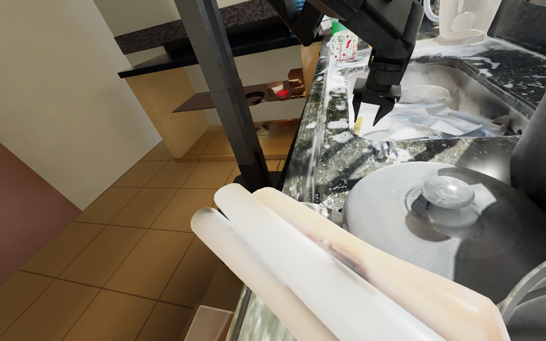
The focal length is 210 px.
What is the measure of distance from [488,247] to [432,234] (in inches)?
1.42

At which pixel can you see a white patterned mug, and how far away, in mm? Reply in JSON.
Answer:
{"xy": [343, 51], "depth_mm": 745}

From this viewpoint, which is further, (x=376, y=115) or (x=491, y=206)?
(x=376, y=115)

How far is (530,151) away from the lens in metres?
0.197

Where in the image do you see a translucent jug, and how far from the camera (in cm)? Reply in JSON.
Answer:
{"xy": [473, 15], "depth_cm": 61.5}

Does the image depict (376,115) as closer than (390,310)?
No

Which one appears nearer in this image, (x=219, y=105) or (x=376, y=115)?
(x=376, y=115)

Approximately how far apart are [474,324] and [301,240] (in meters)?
0.059

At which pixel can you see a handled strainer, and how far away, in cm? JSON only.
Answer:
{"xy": [423, 97], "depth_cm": 58.0}

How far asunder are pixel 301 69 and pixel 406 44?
1.794m

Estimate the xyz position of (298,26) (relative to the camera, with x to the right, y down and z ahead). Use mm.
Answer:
(100, -583, 870)

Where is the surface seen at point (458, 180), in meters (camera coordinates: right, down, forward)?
(0.166, 0.010, 0.189)

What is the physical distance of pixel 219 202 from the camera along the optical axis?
13.8 cm

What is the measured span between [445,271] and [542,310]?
4.7 cm

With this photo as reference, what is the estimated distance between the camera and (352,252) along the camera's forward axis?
9.2 centimetres

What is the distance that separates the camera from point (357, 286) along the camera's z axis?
70 mm

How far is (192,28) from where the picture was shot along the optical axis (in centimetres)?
68.1

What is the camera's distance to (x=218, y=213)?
5.55 inches

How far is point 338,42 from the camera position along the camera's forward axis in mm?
738

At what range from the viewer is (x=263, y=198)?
144 millimetres
